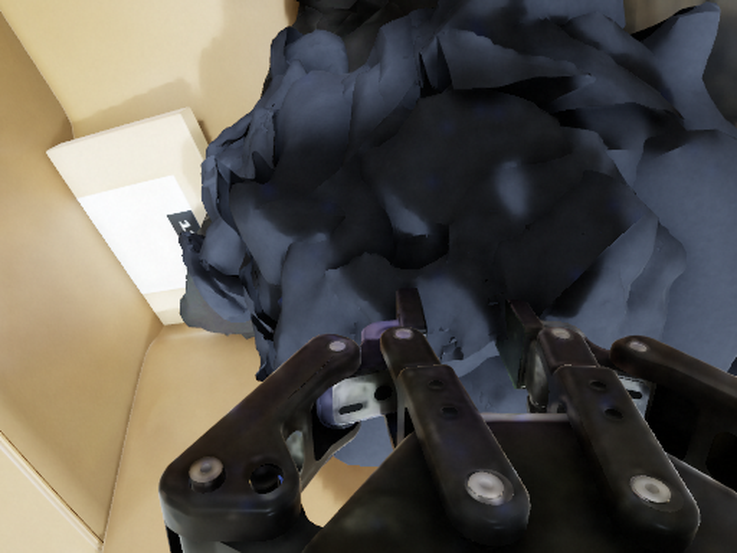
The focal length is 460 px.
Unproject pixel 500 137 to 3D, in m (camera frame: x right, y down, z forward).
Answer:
(0.044, -0.046, 0.153)

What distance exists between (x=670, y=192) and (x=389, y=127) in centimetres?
10.8

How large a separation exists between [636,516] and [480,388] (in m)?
0.112

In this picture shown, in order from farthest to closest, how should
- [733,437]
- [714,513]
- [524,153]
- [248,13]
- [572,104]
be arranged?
[248,13] → [572,104] → [524,153] → [733,437] → [714,513]

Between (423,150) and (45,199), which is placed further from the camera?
(45,199)

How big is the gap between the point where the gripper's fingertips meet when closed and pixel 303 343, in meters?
0.058

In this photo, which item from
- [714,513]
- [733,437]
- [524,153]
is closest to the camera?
[714,513]

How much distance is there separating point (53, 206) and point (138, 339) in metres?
0.168

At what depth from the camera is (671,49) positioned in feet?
0.702

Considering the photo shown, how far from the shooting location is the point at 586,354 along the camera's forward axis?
0.115 metres

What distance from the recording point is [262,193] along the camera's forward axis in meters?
0.185

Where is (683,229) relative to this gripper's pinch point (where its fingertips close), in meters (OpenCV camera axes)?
(0.090, -0.029, 0.005)

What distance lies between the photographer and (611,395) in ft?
0.304

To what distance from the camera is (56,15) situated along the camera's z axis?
0.431m

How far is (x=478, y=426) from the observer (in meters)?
0.084

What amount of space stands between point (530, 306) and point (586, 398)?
6.0cm

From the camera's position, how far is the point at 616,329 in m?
0.167

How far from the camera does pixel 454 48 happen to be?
0.159 meters

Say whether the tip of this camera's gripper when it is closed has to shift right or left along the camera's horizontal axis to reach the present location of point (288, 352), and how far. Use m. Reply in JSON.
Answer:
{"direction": "left", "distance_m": 0.062}

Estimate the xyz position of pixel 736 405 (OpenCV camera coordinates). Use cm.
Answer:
(7.8, 2.7, 9.7)

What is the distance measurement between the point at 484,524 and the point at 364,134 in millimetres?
168

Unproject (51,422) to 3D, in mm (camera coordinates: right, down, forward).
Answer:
(-274, 126, 398)

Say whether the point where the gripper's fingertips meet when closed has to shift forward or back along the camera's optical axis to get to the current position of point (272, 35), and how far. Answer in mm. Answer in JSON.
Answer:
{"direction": "forward", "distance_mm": 276}

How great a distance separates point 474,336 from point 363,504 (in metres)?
0.089

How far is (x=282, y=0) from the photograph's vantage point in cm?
43.3

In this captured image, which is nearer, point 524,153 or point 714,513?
point 714,513
